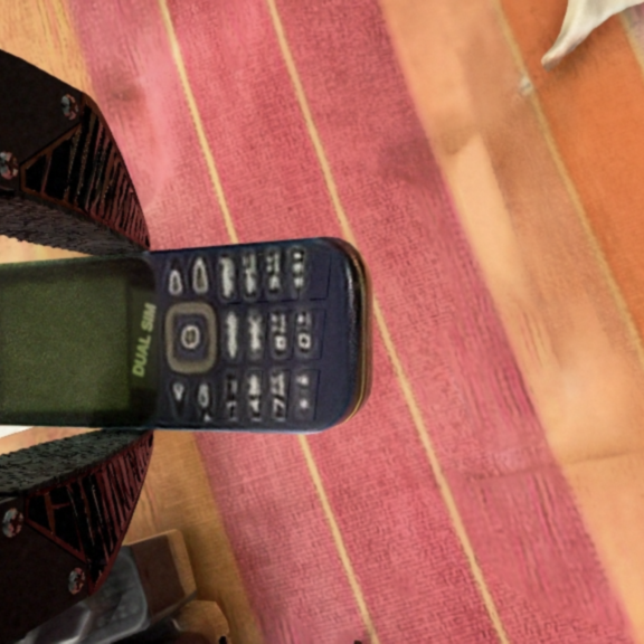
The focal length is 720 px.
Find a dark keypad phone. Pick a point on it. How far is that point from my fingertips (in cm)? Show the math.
Where the fingertips would meet: at (140, 341), depth ≈ 19.7 cm
Dark keypad phone: at (65, 316), depth ≈ 18.7 cm
Forward = object depth − fingertip depth = 18.7 − 19.7 = -1.0 cm
Right of the fingertips ≈ -1.6 cm
Down from the fingertips ≈ -0.7 cm
Distance = √(forward² + right² + down²) = √((-1.0)² + (-1.6)² + (-0.7)²) = 2.0 cm
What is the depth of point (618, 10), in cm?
24.2
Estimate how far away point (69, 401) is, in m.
0.18
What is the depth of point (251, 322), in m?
0.17
